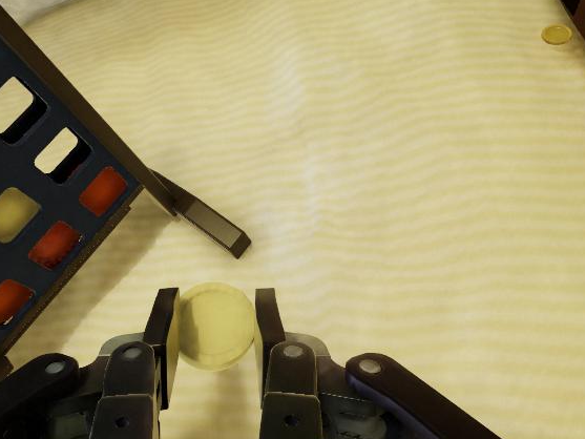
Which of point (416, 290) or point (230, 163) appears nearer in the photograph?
point (416, 290)

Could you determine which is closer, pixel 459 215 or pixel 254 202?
pixel 459 215

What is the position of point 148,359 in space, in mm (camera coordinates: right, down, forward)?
(-37, 35, 116)

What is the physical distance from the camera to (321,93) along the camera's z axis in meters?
0.277

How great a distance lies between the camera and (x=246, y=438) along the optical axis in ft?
0.715

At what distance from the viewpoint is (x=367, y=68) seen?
274mm

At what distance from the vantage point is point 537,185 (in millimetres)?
233

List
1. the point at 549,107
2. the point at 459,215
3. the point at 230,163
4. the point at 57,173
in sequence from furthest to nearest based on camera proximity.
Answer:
the point at 230,163 → the point at 549,107 → the point at 459,215 → the point at 57,173

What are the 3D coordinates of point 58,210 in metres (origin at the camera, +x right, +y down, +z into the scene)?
(-0.110, -0.004, 0.207)

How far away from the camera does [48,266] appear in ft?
0.732

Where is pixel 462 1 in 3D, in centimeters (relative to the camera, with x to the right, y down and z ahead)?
(9.7, -12.9, 28.5)

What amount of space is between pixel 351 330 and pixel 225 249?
0.083 meters

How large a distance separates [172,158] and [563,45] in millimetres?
235

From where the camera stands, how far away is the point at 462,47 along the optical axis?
27.1cm

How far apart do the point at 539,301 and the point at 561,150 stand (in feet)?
0.250

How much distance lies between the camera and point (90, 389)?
112 mm

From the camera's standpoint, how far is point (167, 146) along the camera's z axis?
312 millimetres

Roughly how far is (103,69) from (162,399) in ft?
0.950

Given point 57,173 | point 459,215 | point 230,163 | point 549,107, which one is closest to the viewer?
point 57,173

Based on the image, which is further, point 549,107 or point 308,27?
point 308,27

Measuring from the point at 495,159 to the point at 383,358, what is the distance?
15.1 cm

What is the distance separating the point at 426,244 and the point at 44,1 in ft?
1.359

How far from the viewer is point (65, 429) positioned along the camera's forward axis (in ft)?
0.369
